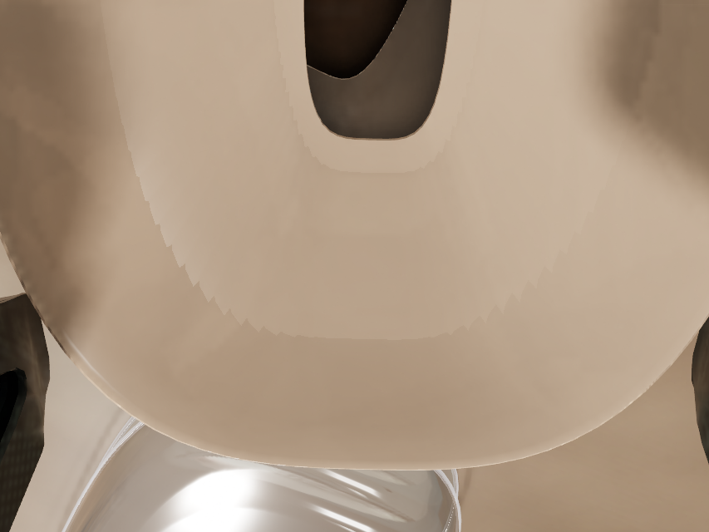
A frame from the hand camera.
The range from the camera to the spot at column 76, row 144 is 0.080 meters.
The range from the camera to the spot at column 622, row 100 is 0.081 meters.
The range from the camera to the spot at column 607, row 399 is 0.091 meters.
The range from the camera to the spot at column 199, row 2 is 0.080 meters.
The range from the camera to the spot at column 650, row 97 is 0.080 meters.
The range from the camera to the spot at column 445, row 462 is 0.095 meters.
